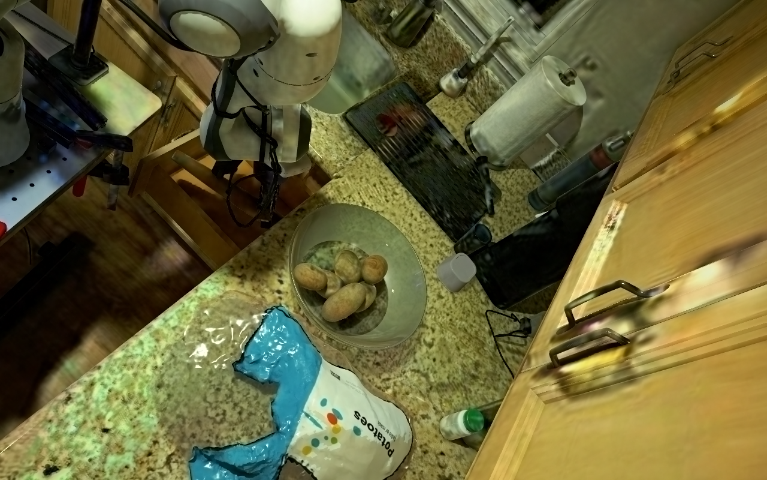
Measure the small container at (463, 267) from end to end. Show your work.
Physical span ≈ 9.1 cm
Edge pixels: (443, 284), (469, 258)
Apparent span = √((469 - 443)² + (284 - 258)²) = 37 px
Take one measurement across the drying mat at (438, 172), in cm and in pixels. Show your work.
Physical span ≈ 41.8 cm
Edge pixels: (373, 98), (479, 219)
Apparent span = √((479 - 373)² + (219 - 98)²) = 161 px
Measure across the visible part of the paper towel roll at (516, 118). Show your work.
Physical span ≈ 29.0 cm
Edge pixels: (477, 150), (562, 82)
Apparent span = √((562 - 477)² + (150 - 82)²) = 109 px
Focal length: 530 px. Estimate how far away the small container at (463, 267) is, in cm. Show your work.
Depth = focal length · physical span / apparent span = 530 · 9.1 / 37 = 130.4 cm
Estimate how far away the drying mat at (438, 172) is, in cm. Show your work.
Depth = focal length · physical span / apparent span = 530 · 41.8 / 161 = 137.6 cm
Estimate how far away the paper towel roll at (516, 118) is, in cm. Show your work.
Depth = focal length · physical span / apparent span = 530 · 29.0 / 109 = 141.0 cm
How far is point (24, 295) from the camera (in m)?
1.528
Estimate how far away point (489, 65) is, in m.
1.571
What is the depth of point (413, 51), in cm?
160.4
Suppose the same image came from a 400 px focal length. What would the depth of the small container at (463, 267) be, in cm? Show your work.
Depth = focal length · physical span / apparent span = 400 · 9.1 / 37 = 98.4 cm
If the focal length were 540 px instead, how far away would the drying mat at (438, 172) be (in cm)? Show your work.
Depth = focal length · physical span / apparent span = 540 · 41.8 / 161 = 140.2 cm
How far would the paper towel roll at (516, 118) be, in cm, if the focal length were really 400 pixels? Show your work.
Depth = focal length · physical span / apparent span = 400 · 29.0 / 109 = 106.4 cm
